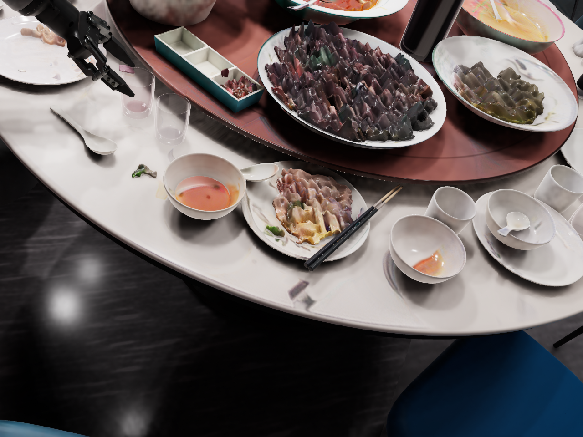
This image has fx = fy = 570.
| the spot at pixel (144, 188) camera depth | 87.3cm |
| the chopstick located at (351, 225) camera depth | 88.8cm |
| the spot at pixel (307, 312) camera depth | 79.5cm |
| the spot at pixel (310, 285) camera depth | 82.7cm |
